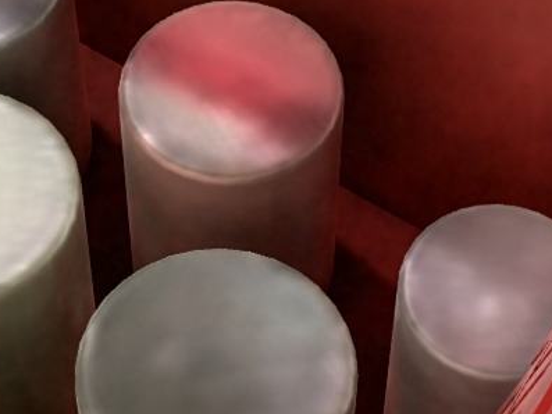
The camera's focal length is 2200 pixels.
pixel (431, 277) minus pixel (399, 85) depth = -7.0 cm
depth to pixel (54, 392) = 49.4 cm
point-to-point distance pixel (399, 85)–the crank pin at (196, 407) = 12.0 cm
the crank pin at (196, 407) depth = 43.3 cm
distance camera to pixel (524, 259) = 45.3 cm
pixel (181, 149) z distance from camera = 46.6 cm
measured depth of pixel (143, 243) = 50.3 cm
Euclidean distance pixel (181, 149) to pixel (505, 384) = 8.5 cm
